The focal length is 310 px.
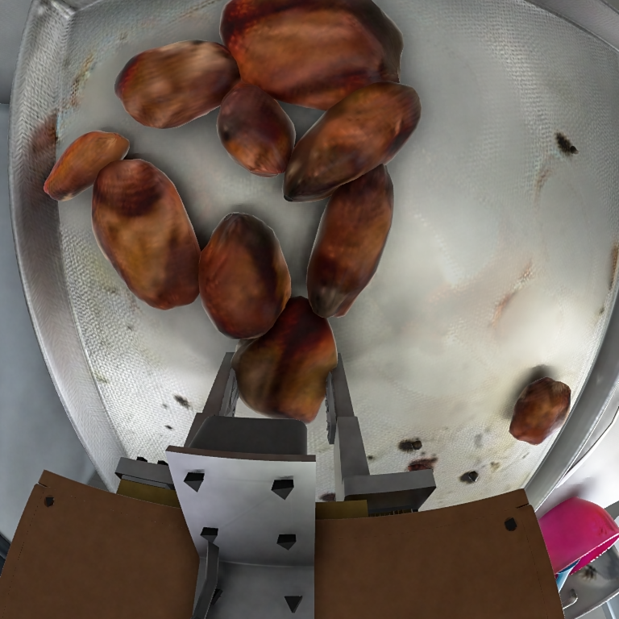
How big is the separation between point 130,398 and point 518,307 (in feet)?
0.78

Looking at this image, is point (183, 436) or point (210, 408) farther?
point (183, 436)

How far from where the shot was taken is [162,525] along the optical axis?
6.0 cm

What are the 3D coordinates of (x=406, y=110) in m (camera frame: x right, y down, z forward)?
(0.035, -0.071, 0.090)

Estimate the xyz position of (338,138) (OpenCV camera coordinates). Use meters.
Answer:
(0.009, -0.056, 0.089)

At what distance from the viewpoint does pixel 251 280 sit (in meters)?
0.11

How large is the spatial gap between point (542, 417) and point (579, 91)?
0.610ft

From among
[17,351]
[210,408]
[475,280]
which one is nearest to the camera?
[210,408]

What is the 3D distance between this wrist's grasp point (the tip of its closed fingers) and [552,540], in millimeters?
363

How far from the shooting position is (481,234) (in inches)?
4.89

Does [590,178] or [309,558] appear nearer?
[309,558]

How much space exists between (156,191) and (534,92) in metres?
0.18

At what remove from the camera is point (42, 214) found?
0.12 m

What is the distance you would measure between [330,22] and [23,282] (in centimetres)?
19.0

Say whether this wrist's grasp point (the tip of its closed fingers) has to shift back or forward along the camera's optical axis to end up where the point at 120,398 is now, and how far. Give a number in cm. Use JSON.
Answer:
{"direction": "forward", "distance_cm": 2.9}

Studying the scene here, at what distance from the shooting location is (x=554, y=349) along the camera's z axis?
14.5 centimetres

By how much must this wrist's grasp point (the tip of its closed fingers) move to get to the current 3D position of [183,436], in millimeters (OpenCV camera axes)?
(-71, 57, 37)

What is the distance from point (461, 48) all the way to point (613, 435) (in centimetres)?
36.3

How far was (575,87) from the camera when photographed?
3.44 inches

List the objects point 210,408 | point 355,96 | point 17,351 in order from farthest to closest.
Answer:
1. point 17,351
2. point 210,408
3. point 355,96

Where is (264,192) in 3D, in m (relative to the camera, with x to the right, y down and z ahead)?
(-0.019, -0.050, 0.123)

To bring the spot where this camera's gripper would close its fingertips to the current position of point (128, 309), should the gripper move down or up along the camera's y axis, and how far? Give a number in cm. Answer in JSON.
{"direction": "up", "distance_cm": 2.7}

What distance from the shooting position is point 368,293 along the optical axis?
138mm

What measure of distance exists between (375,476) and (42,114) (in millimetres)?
227

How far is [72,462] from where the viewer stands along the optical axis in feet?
1.18

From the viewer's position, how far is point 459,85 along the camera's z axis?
0.324ft

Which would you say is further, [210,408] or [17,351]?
[17,351]
